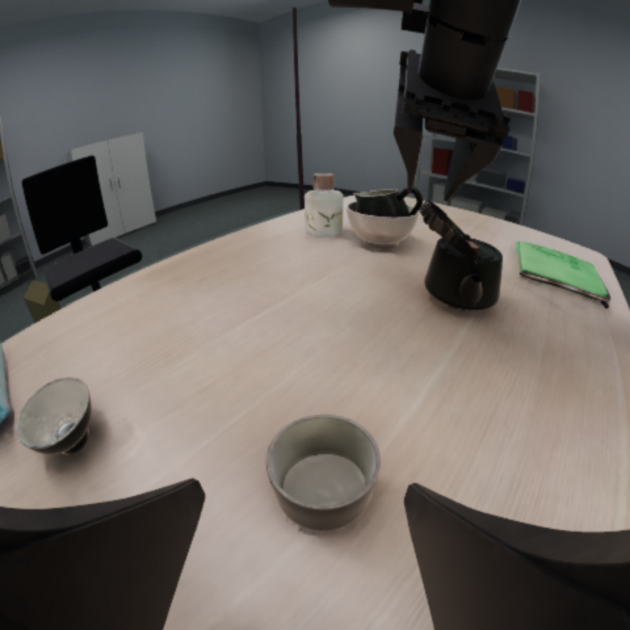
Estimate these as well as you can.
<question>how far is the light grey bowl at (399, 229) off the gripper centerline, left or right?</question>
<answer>Looks like 12.1cm to the right.</answer>
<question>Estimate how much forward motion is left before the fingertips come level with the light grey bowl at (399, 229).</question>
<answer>About 39.3cm, forward only.</answer>
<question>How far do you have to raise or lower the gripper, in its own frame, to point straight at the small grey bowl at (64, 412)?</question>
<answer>In the end effector's frame, the vertical correction needed to align with the small grey bowl at (64, 412) is 5.4cm down.</answer>
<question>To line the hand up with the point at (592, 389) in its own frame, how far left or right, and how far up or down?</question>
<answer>The sideways and vertical offset from the gripper's axis to the point at (592, 389) is 26.5cm to the right and 5.7cm down.</answer>
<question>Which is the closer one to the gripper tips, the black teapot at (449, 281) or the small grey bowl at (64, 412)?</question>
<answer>The nearer one: the small grey bowl.</answer>
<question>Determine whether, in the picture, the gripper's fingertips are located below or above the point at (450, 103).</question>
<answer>The gripper's fingertips appear below the point at (450, 103) in the picture.</answer>
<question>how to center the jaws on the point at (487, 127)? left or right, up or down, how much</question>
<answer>Move 12.3cm to the right and 14.4cm up to align with the point at (487, 127).</answer>
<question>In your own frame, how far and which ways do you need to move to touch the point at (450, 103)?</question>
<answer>That's 9.7cm to the right, 15.9cm up and 15.8cm forward.</answer>
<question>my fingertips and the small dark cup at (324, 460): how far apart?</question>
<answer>8.5cm away.</answer>
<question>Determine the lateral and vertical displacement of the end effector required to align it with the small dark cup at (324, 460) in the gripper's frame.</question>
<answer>The sideways and vertical offset from the gripper's axis to the small dark cup at (324, 460) is 0.8cm to the right and 5.7cm down.</answer>
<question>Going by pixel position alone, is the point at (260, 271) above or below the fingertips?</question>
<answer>The point at (260, 271) appears above the fingertips in the photo.</answer>
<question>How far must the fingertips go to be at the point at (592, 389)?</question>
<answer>Distance is 29.0cm.</answer>
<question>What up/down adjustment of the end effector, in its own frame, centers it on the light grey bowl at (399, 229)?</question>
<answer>Jog 2.5cm up.</answer>
